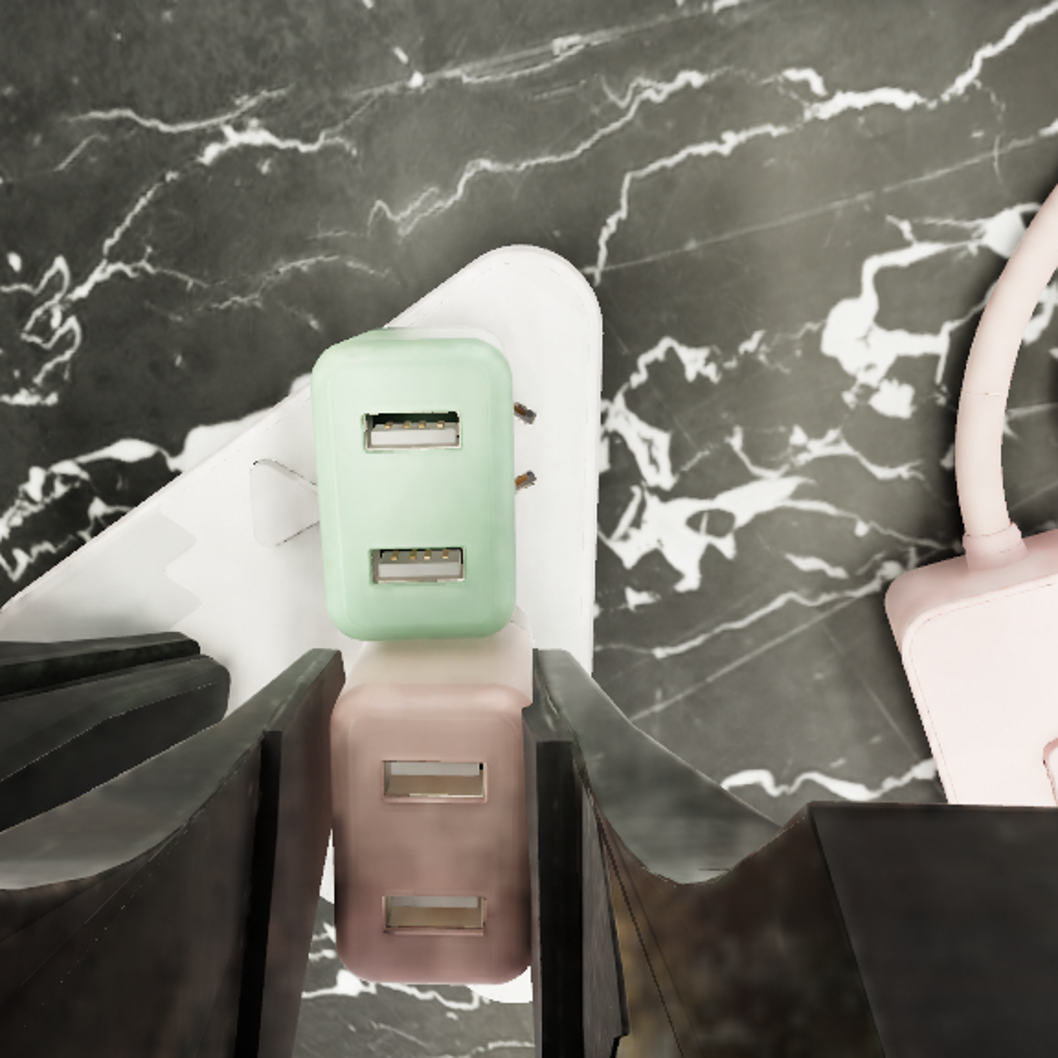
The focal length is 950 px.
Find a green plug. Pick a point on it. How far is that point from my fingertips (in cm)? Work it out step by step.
Where the fingertips would meet: pixel (447, 633), depth ≈ 14.2 cm
Green plug: pixel (443, 408), depth ≈ 12.2 cm
Ahead = object depth − fingertip depth = 12.2 − 14.2 = -2.0 cm
Right of the fingertips ≈ 0.0 cm
Down from the fingertips ≈ -3.1 cm
Total distance = √(ahead² + right² + down²) = √((-2.0)² + 0.0² + (-3.1)²) = 3.7 cm
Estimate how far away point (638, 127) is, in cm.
18.1
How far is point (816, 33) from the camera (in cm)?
17.1
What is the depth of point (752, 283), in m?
0.183
